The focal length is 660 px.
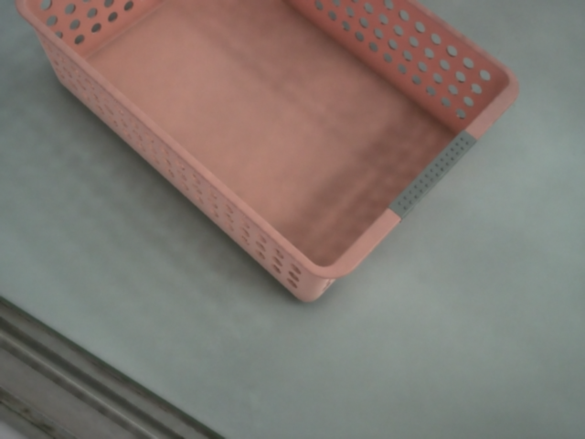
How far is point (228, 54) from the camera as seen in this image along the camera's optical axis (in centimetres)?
54.3

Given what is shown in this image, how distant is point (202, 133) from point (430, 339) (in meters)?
0.230

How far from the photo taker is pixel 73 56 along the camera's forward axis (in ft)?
1.405

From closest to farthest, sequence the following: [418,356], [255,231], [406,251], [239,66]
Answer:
[255,231], [418,356], [406,251], [239,66]

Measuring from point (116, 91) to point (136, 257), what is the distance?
11.7 cm

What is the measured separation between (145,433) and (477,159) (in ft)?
1.057

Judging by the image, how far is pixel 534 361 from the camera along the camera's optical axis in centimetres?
46.0

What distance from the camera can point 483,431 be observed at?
0.436 m

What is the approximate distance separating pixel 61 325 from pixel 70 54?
0.179 m

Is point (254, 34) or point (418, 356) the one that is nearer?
point (418, 356)

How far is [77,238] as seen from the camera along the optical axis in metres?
0.467

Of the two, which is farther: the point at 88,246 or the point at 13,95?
the point at 13,95

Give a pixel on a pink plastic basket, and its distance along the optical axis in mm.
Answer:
[227,137], 509 mm

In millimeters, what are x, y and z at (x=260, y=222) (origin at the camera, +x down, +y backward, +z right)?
(2, -390, -19)

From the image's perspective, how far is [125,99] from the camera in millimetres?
418

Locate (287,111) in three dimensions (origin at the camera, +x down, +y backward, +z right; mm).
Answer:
(-86, -525, -4)

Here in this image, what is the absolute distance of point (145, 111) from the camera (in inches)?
20.19

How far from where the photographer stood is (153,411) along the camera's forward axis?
450 millimetres
